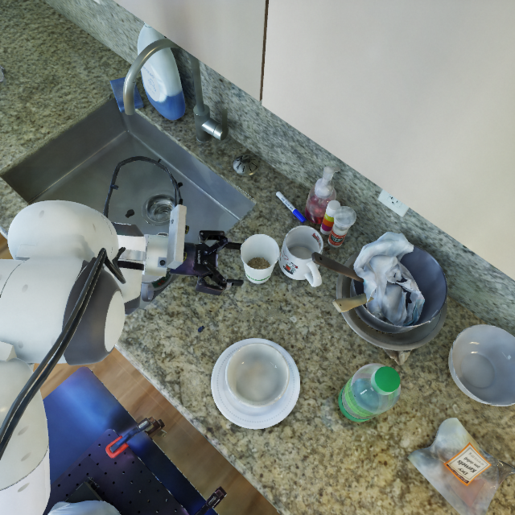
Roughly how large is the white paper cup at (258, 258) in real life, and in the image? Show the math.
Physical size ≈ 8.6 cm
Edge pixels: (243, 263), (279, 252)
Apparent size = √((279 − 243)² + (263 − 252)²) = 38 px
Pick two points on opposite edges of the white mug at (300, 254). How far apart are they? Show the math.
Physical size ≈ 13.0 cm
Edge pixels: (299, 279), (302, 225)
Apparent size = √((302 − 299)² + (279 − 225)²) = 54 px
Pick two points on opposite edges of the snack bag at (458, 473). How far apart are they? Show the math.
Physical size ≈ 12.1 cm
Edge pixels: (439, 492), (483, 449)
Apparent size = √((483 − 439)² + (492 − 449)²) = 62 px
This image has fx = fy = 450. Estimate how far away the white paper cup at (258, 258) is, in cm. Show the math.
Distance = focal length × physical size / apparent size = 450 × 8.6 / 38 = 101.8 cm
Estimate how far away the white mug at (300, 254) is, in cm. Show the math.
Distance = focal length × physical size / apparent size = 450 × 13.0 / 54 = 108.3 cm
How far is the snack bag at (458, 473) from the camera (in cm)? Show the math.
Distance = focal length × physical size / apparent size = 450 × 12.1 / 62 = 87.8 cm
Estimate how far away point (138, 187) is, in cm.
139.2
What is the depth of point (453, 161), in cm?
41.2
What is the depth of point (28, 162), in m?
1.256
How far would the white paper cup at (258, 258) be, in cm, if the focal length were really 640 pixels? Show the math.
Distance = focal length × physical size / apparent size = 640 × 8.6 / 38 = 144.8 cm
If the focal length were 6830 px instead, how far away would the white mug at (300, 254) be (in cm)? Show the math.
Distance = focal length × physical size / apparent size = 6830 × 13.0 / 54 = 1644.3 cm
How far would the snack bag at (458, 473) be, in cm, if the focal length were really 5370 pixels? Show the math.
Distance = focal length × physical size / apparent size = 5370 × 12.1 / 62 = 1048.0 cm
